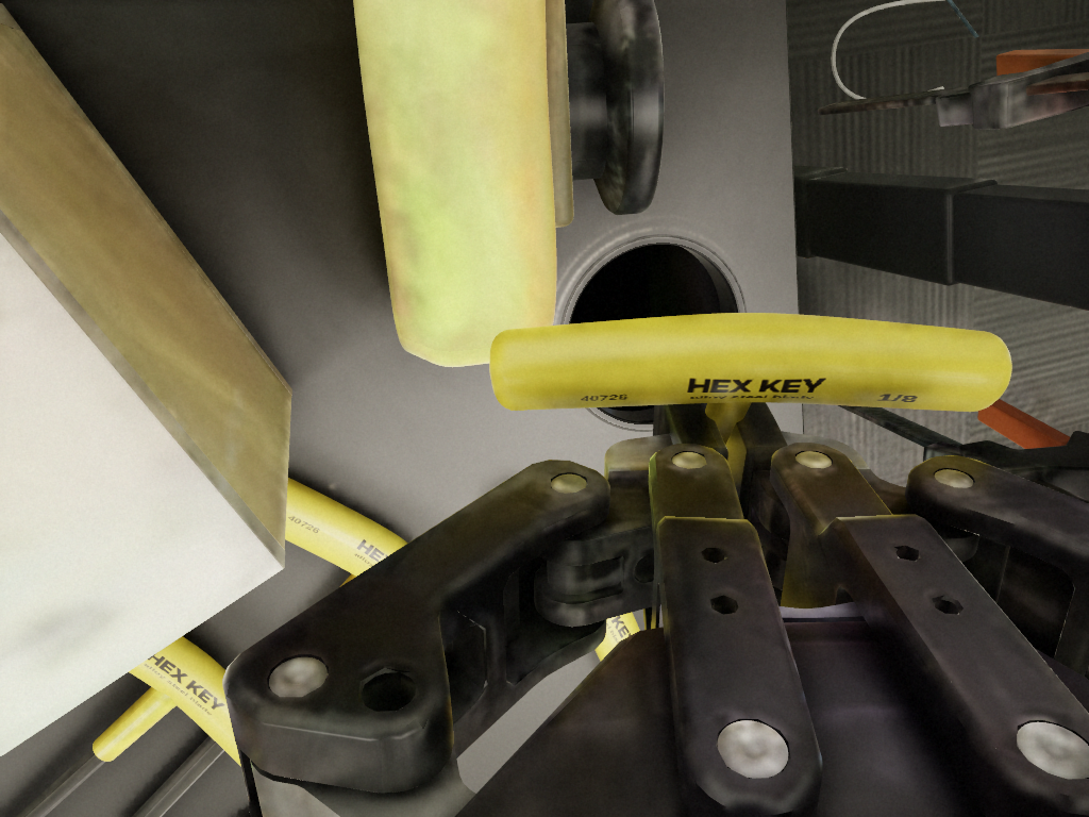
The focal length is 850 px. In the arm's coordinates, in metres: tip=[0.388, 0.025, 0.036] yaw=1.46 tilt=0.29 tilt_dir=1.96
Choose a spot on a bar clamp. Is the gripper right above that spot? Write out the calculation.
Bar clamp: at (1055, 77)
Where the gripper would land: (546, 303)
Gap right in the image ≈ 0.251 m
Gap up in the image ≈ 0.076 m
Image right, in the arm's axes = (cos(yaw), sin(yaw)) = (cos(1.46), sin(1.46)) = (0.111, 0.994)
Image up, in the arm's axes = (-sin(yaw), cos(yaw)) = (-0.994, 0.111)
Move = gap right * image right + gap up * image up = 0.251 * (0.111, 0.994) + 0.076 * (-0.994, 0.111) = (-0.048, 0.258) m
Goal = tip + move = (0.388, 0.025) + (-0.048, 0.258) = (0.340, 0.283) m
Distance to move = sqrt((-0.048)^2 + 0.258^2) = 0.262 m
Lined up (within 0.02 m)? 0.262 >= 0.02, so no
